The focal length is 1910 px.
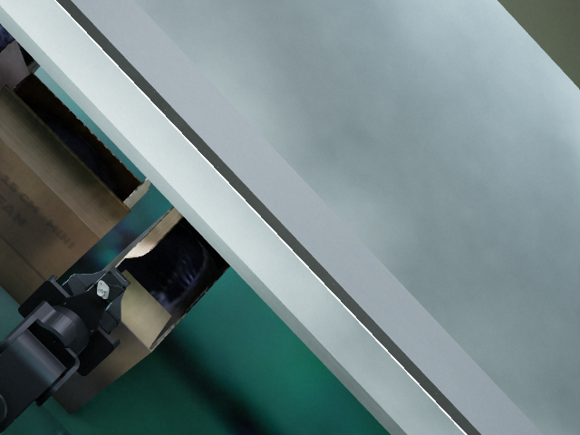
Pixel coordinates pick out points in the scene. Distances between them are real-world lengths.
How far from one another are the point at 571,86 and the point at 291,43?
36.3 cm

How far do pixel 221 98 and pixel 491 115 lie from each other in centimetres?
50.5

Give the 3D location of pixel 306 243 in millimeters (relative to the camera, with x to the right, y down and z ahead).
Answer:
(14, 22, 1629)

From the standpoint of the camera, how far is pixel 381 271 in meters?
1.657

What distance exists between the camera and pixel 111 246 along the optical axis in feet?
8.007

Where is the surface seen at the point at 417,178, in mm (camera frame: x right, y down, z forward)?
(132, -40, 1979)

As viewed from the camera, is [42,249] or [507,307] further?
[42,249]

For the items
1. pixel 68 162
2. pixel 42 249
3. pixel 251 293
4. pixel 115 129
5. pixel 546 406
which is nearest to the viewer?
pixel 115 129

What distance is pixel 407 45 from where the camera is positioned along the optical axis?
6.715 ft

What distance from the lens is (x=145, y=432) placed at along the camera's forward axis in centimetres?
235.8

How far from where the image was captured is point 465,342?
1.925 m

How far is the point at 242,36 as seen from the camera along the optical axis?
1.939 meters

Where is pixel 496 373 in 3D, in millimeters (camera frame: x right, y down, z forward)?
(208, 158, 1929)

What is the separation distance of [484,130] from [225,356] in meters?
0.570

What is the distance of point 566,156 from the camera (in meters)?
2.099

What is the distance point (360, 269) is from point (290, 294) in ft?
0.679

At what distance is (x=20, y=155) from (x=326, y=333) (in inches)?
19.30

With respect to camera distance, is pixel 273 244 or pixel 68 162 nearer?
pixel 273 244

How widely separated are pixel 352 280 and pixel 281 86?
0.360 m

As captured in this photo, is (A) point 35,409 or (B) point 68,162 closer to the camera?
(B) point 68,162

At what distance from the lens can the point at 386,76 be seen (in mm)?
2014

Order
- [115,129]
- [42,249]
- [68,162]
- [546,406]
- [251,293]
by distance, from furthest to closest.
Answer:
1. [251,293]
2. [42,249]
3. [68,162]
4. [546,406]
5. [115,129]

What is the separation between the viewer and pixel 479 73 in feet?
6.835
